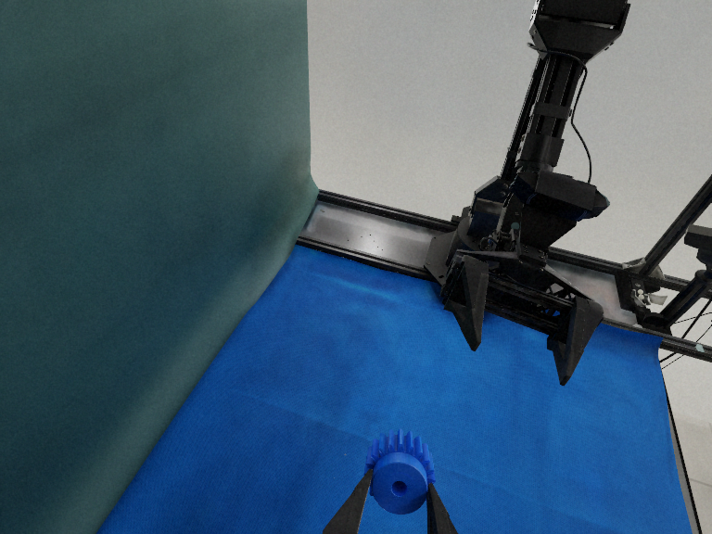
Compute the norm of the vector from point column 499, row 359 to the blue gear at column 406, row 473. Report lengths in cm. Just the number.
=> 37.1
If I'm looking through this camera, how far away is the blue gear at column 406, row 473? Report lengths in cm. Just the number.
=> 34.8
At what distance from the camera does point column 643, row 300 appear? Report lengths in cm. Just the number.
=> 76.4
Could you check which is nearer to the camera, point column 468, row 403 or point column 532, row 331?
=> point column 468, row 403
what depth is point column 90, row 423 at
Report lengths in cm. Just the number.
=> 44.6
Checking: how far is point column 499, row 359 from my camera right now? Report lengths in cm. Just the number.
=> 66.1
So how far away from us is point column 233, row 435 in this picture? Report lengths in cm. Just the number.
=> 54.8
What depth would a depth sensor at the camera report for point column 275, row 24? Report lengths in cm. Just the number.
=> 59.6
